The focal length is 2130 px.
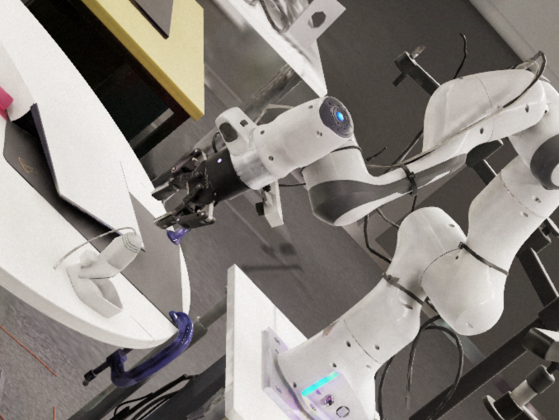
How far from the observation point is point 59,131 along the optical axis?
3.540 m

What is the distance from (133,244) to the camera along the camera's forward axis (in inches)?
127.82

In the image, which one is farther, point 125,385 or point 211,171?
point 125,385

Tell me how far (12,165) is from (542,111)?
0.846 metres

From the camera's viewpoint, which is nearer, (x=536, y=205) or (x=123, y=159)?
(x=536, y=205)

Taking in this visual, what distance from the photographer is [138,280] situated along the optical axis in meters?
3.529

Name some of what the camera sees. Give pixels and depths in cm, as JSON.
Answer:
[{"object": "blue clamp", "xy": [134, 376], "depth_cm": 350.4}]

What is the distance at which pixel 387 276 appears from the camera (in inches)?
143.53

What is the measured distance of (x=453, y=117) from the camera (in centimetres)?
332.7

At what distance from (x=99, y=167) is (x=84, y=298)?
42.0 cm

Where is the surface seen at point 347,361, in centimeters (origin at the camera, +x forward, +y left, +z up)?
(366.1, -11.7, -26.1)

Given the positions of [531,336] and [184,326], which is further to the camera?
[184,326]

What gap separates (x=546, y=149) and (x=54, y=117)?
0.816 m

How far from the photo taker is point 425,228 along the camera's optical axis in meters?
3.657

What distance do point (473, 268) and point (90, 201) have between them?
0.651 m

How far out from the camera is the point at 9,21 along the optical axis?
3.946 metres

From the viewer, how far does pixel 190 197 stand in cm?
330.3

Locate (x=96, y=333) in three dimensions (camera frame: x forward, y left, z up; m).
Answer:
(3.238, 0.279, -0.189)
